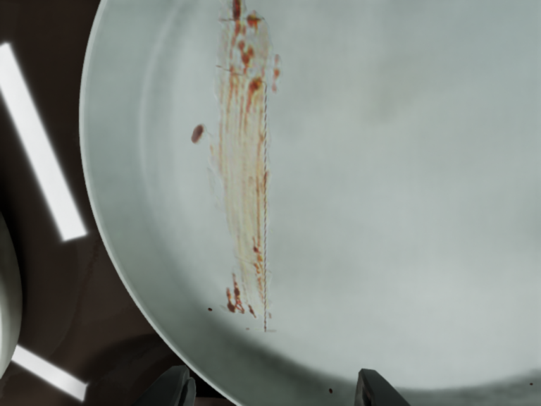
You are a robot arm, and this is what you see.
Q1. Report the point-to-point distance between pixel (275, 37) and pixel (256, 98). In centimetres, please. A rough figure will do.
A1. 2 centimeters

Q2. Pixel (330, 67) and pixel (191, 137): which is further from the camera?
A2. pixel (191, 137)

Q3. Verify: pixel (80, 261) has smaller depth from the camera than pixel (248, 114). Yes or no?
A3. no

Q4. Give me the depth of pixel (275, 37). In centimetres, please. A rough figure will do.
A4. 13 centimeters

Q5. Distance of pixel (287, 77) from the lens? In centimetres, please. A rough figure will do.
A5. 13 centimeters

